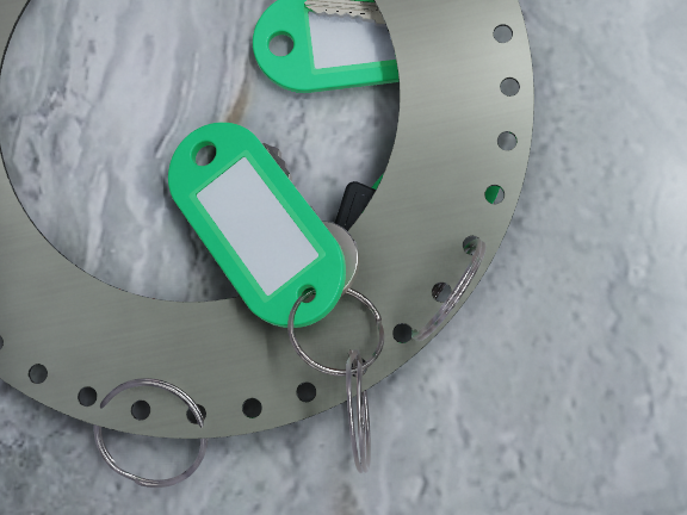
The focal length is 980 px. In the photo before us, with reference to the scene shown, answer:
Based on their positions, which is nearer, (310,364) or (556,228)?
(310,364)

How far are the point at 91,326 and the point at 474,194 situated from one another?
8.2 cm

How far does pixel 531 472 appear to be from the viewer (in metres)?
0.206

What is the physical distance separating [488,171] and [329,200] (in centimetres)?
3.5

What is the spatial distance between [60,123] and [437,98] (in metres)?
0.081

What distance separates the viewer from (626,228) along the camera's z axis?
21.1cm

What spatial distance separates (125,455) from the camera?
0.675 ft

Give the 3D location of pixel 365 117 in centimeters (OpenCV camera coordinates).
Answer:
(0.5, -3.0, 21.3)

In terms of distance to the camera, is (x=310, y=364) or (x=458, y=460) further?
(x=458, y=460)

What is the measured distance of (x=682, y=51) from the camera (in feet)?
0.705

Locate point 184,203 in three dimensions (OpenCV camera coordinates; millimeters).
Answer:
(-33, -11, 205)

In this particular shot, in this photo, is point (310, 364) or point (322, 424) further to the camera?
point (322, 424)

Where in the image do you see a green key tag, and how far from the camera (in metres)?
[245, 205], 0.201 metres

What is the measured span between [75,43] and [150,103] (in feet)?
0.069

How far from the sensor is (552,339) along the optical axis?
0.684 ft

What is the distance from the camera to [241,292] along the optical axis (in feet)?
0.640

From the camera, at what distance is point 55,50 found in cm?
21.4

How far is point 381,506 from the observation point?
8.07 inches
